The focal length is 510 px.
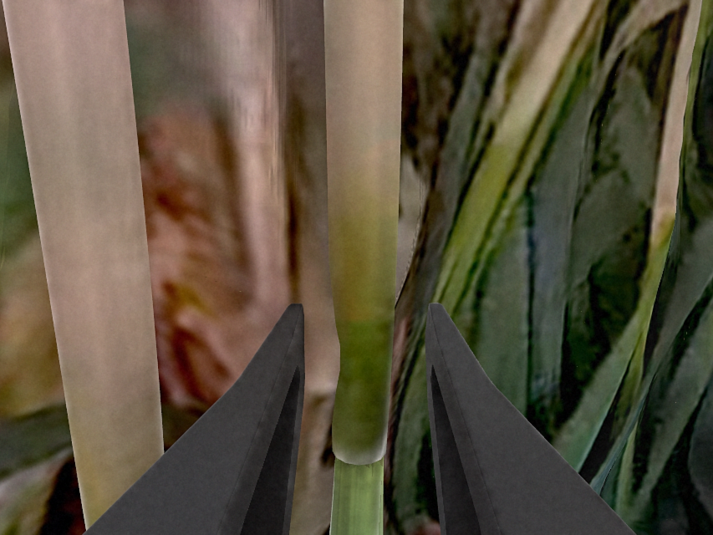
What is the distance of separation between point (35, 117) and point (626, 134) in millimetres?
187

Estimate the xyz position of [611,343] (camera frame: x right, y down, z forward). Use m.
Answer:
(0.107, 0.032, 0.209)

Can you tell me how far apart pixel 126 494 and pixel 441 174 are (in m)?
0.12

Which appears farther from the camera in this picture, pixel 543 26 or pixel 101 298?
pixel 543 26

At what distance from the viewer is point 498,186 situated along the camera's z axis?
171 millimetres

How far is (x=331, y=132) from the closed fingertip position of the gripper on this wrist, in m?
0.05

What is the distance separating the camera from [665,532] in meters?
0.25

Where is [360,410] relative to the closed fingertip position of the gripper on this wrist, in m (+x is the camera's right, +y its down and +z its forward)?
(-0.001, 0.025, 0.003)

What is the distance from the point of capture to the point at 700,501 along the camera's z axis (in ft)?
0.83

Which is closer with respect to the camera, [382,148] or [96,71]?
[96,71]

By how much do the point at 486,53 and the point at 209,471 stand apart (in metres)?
0.14

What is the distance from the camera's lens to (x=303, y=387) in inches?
5.00

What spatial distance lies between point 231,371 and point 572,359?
14.6 centimetres

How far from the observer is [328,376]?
133mm

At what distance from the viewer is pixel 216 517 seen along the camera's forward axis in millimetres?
68

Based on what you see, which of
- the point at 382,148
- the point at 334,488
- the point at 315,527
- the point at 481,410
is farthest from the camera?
the point at 315,527

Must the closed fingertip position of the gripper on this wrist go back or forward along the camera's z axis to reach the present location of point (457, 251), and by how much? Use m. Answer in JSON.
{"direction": "forward", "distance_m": 0.042}

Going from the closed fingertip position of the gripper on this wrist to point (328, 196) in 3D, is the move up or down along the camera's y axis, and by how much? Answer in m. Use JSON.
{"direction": "up", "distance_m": 0.031}

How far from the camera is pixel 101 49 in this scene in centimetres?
8.9

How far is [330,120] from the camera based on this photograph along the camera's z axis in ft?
0.40

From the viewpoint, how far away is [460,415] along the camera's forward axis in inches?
3.45

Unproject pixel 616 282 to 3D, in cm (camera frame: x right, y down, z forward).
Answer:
(10.8, 0.6, 20.7)

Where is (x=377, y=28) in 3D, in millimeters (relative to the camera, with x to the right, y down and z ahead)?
(5, -53, 112)

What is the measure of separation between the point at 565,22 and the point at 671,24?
5.6 cm

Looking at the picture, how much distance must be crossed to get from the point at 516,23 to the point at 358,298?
9.8 cm

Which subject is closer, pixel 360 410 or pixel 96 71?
pixel 96 71

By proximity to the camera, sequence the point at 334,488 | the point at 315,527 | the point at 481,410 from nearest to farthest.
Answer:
1. the point at 481,410
2. the point at 334,488
3. the point at 315,527
